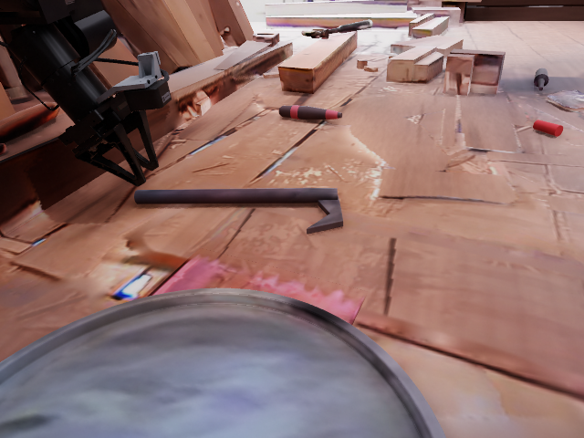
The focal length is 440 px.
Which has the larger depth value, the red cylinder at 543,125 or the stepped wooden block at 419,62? the stepped wooden block
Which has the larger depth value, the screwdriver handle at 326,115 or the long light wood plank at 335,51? the long light wood plank
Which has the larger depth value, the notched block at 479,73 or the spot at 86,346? the notched block at 479,73
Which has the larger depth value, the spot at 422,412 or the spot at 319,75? the spot at 319,75
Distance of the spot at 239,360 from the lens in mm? about 338 millimeters
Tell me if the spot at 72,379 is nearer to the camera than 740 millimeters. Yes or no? yes
